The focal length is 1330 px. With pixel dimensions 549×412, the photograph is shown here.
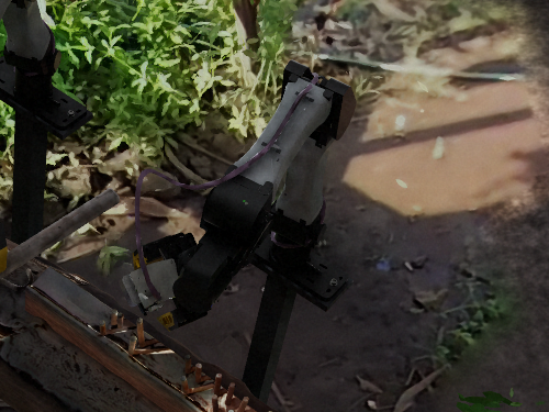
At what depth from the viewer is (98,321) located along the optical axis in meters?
1.98

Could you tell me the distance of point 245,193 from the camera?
66.78 inches

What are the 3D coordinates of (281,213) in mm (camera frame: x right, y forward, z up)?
(11, 2051, -12)

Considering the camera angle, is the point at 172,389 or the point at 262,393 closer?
the point at 172,389

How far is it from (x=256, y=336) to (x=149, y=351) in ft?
1.29

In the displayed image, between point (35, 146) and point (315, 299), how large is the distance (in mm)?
628

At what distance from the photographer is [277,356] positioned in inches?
93.20

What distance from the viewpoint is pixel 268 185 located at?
170.4 centimetres

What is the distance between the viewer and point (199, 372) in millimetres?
1908

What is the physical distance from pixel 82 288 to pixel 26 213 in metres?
0.56

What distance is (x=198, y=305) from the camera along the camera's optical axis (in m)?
1.70

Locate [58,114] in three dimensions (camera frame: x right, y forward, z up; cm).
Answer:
(-37.5, 232.0, 15.8)

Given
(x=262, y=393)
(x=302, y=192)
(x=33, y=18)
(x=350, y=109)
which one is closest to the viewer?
(x=350, y=109)

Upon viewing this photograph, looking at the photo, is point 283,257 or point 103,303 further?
point 283,257

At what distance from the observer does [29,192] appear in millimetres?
2493

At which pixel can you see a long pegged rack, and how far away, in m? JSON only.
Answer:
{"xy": [135, 358], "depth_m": 1.944}

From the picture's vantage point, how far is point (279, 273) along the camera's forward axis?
2.16 metres

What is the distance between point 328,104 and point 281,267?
43.0cm
